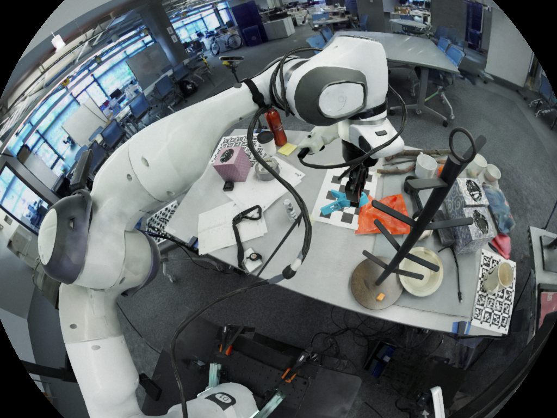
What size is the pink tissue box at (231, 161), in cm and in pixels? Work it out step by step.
Real size ≈ 15.3 cm
Opposite edges: (231, 147), (233, 180)
Size in pixels = √((233 − 231)² + (180 − 147)²) = 33 px
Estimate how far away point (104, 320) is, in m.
0.188
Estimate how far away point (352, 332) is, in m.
1.071
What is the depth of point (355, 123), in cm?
29.4
